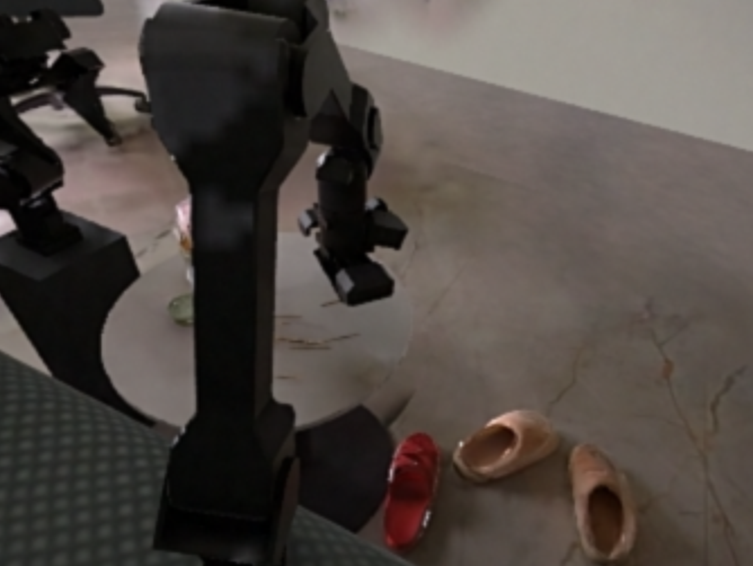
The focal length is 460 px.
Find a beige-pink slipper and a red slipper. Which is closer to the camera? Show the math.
Beige-pink slipper: pixel (519, 431), depth ~ 96.9 cm
Red slipper: pixel (400, 510), depth ~ 87.4 cm
Compare the depths: 87.4 < 96.9
Closer to the camera: red slipper
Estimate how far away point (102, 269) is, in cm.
72.8
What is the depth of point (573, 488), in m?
0.94
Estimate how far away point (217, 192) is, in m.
0.25
